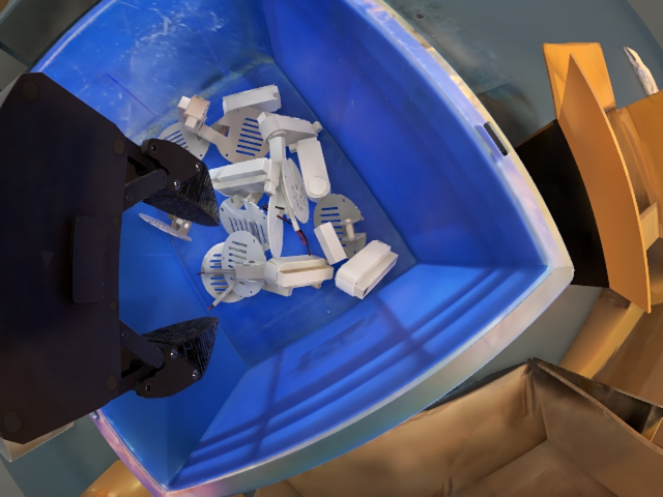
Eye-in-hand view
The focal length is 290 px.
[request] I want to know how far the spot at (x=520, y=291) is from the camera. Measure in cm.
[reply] roughly 12.4 centimetres
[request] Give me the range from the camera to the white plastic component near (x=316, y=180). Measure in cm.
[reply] roughly 30.4 centimetres
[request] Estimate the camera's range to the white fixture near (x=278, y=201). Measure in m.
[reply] roughly 0.299 metres
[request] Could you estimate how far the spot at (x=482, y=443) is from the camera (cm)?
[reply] roughly 32.0 centimetres
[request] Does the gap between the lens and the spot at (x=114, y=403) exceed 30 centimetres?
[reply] no
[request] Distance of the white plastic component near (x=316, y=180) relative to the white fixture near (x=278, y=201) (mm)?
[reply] roughly 47 millimetres
